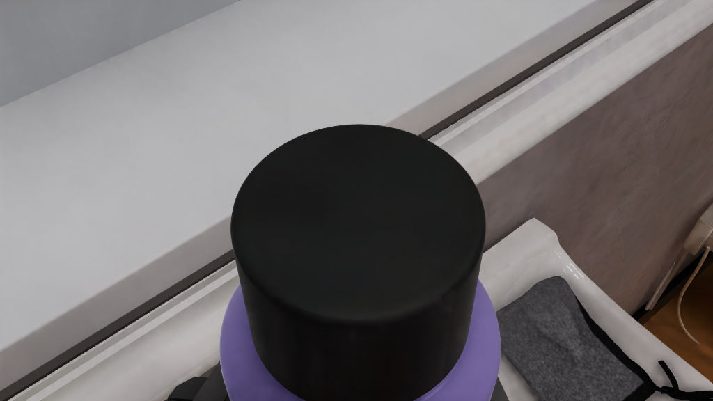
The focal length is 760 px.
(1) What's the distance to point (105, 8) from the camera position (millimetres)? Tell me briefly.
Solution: From where the picture was taken, point (105, 8) is about 275mm away.
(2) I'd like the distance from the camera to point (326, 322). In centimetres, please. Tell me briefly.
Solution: Point (326, 322) is at a depth of 8.4cm.
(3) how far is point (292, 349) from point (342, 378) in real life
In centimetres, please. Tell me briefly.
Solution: The distance of point (342, 378) from point (292, 349) is about 0.7cm.
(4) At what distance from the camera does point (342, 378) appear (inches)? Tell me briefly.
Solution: In camera coordinates, point (342, 378) has a depth of 3.7in.
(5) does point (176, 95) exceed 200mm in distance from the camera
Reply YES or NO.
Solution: YES
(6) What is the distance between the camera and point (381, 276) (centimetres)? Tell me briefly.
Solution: The distance from the camera to point (381, 276) is 8.7cm.
